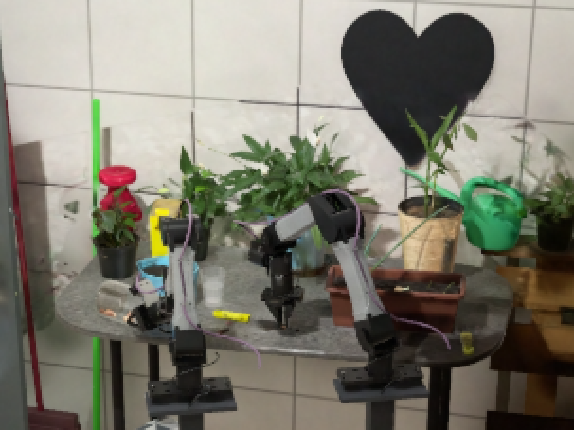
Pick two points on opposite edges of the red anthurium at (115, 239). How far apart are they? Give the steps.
Actual size ≈ 13.4 cm
Edges: (93, 241), (139, 238)
Apparent size = √((139 − 93)² + (241 − 238)²) = 46 px
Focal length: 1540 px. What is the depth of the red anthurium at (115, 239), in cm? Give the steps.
Depth = focal length × actual size ÷ apparent size = 1540 × 13.4 ÷ 46 = 448.6 cm
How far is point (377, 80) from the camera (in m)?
4.336
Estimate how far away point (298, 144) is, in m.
4.256
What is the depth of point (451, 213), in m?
4.235
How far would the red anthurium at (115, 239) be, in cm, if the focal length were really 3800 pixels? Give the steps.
Depth = focal length × actual size ÷ apparent size = 3800 × 13.4 ÷ 46 = 1107.0 cm
